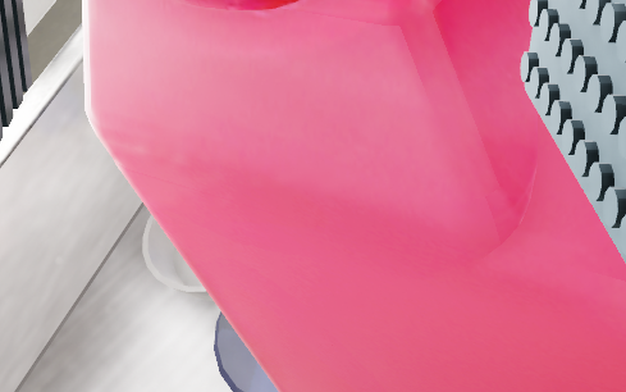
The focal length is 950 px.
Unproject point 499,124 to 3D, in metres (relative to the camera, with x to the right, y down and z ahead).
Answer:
(0.038, -0.015, 0.196)

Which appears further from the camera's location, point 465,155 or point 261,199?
point 261,199

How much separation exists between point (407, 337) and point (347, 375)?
5.9 centimetres

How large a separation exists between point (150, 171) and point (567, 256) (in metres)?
0.113

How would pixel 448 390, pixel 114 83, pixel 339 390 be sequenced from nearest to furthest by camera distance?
pixel 114 83, pixel 448 390, pixel 339 390

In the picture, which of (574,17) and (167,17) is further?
(167,17)

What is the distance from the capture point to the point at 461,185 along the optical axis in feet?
0.639

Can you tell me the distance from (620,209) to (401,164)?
128 millimetres

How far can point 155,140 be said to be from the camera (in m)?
0.237

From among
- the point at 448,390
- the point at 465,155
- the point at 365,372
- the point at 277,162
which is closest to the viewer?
the point at 465,155

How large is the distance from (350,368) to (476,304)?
0.305 ft

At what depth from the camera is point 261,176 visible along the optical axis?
0.223 m

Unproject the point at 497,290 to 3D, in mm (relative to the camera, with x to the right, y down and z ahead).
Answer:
(41, 21, 211)

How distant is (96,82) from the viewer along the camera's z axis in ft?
0.797

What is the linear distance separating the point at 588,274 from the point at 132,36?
120 millimetres

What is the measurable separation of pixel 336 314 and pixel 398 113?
0.091 metres

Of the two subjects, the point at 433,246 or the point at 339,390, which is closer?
the point at 433,246

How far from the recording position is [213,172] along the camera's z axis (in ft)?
0.766

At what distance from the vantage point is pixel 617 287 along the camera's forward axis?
19.1cm

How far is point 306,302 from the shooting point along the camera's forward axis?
0.276 metres

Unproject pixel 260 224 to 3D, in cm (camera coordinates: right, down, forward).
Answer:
(-1.4, 0.7, 24.5)

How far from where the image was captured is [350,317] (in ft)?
0.879

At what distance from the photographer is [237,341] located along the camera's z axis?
59.5cm
